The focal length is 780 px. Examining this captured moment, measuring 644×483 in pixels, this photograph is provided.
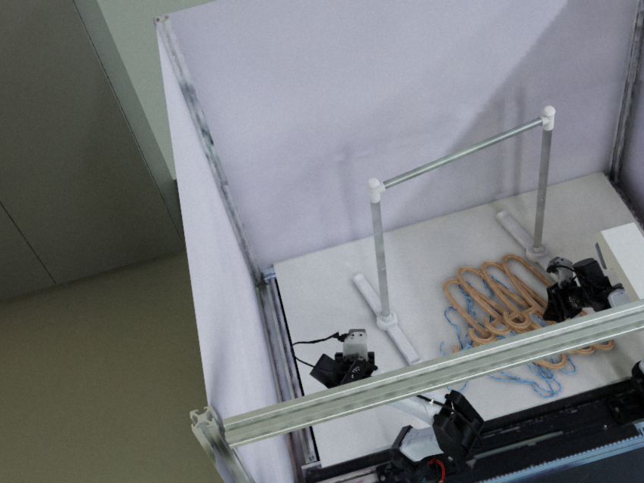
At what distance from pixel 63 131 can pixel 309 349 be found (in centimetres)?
139.2

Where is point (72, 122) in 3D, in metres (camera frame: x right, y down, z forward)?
(-0.940, -0.447, 2.938)

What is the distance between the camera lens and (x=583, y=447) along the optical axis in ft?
6.296

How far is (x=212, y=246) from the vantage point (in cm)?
165.9

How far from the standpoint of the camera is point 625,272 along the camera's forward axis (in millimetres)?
1047

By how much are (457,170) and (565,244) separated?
393 millimetres

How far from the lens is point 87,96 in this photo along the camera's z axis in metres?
2.873

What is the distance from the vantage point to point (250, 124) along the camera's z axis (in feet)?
6.694

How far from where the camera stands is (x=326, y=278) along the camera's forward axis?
2.389 meters

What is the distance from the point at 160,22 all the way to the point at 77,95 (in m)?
1.233

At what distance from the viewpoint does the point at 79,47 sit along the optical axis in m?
2.723

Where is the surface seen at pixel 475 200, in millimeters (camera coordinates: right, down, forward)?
(485, -130, 2462)

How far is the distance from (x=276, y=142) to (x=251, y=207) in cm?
24.5

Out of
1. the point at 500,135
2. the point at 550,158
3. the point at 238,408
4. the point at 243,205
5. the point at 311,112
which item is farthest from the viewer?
the point at 550,158

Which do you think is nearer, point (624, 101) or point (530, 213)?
point (624, 101)

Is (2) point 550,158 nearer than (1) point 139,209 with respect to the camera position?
Yes

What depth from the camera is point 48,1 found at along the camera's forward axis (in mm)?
2578
